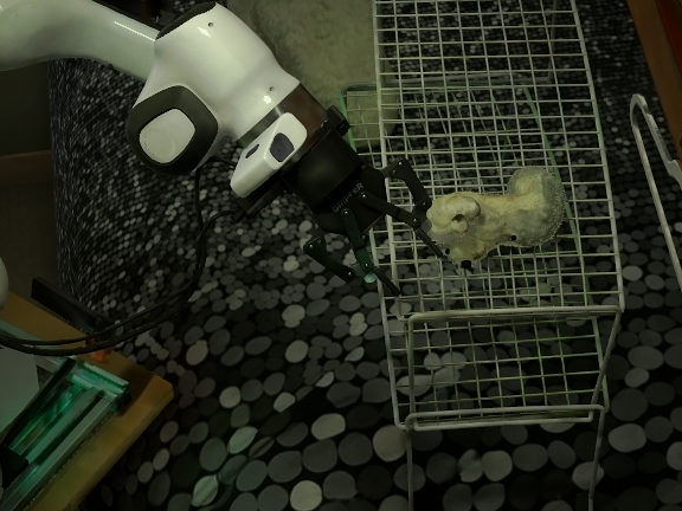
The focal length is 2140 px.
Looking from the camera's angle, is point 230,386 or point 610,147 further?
point 610,147

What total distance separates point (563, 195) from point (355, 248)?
31.5 centimetres

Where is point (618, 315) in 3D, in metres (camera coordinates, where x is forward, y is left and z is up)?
(2.317, -0.300, -0.065)

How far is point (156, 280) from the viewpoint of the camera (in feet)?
9.42

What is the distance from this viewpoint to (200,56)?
2114mm

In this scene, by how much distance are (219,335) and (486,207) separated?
0.57 meters

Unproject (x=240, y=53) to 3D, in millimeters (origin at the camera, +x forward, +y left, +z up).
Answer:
(2116, 99, 199)

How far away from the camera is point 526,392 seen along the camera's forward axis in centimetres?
269.5

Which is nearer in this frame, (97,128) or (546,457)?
(546,457)

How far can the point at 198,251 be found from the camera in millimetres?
2260

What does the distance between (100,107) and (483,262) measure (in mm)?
660

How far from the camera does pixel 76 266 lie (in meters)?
3.02

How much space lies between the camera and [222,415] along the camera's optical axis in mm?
2715

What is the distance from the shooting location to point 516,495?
8.483 feet

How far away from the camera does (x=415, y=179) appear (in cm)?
216.7

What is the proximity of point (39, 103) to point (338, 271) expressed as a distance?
1.84m

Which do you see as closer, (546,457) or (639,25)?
(639,25)

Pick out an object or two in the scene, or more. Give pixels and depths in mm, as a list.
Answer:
- white wire rack (452, 314): 2302 mm
- cream plush animal (477, 233): 2323 mm
